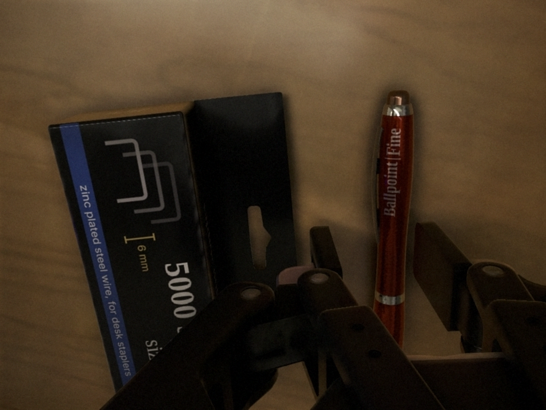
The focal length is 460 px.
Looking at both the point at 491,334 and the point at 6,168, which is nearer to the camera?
the point at 491,334

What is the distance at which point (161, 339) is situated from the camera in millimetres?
158

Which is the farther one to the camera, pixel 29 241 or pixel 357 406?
pixel 29 241

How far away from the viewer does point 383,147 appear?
16.2cm

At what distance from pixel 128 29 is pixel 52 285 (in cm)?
10.5

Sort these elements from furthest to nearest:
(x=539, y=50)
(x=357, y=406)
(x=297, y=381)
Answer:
(x=297, y=381) > (x=539, y=50) > (x=357, y=406)

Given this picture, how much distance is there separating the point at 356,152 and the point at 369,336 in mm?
96

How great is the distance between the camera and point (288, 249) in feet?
0.589

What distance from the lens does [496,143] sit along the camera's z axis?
0.174 meters

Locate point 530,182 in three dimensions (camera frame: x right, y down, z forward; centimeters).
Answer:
(10.1, -0.9, 18.0)

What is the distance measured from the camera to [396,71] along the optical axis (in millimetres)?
164

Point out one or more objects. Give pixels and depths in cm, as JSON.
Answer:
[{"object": "red pen", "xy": [388, 217], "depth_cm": 16.9}]

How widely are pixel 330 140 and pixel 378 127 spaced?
0.018m

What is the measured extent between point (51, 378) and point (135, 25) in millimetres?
151

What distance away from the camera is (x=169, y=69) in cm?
16.0

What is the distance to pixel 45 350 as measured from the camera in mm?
194

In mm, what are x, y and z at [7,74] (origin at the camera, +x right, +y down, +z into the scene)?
(-92, -45, 158)

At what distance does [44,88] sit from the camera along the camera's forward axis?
0.160 meters
